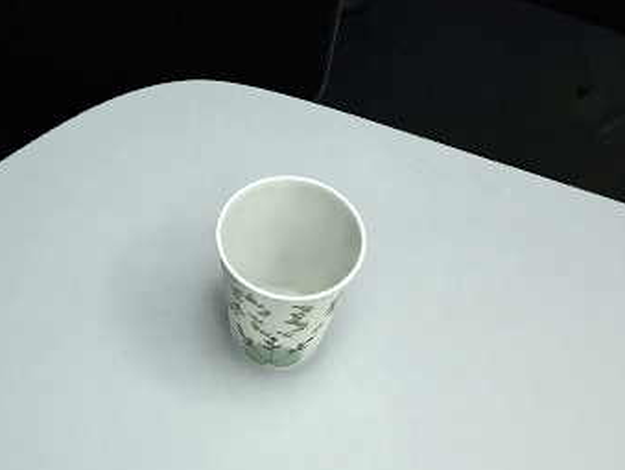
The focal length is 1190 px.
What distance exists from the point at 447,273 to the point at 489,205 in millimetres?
71

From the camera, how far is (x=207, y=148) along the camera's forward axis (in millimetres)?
859

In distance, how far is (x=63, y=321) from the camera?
0.765 metres

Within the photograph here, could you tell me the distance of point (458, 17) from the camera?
6.507ft

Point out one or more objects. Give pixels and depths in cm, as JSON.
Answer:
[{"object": "paper cup", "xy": [279, 305], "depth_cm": 67.3}]

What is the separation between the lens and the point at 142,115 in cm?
87.0

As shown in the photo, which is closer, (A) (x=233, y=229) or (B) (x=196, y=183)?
(A) (x=233, y=229)

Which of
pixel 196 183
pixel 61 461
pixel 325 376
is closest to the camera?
pixel 61 461

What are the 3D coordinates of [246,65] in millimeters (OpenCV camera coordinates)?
(-69, -176, 1223)

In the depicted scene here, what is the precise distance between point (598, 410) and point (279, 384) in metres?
0.207

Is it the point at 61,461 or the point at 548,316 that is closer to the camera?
the point at 61,461

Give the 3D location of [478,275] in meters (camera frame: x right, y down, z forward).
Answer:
(0.114, 0.028, 0.820)

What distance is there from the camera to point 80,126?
2.814 feet

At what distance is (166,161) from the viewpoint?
0.848 metres

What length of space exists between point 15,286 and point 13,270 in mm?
13

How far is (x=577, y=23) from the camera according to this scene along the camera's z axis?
200.7 centimetres

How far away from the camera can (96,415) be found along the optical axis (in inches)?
28.77

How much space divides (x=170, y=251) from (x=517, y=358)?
0.794 feet
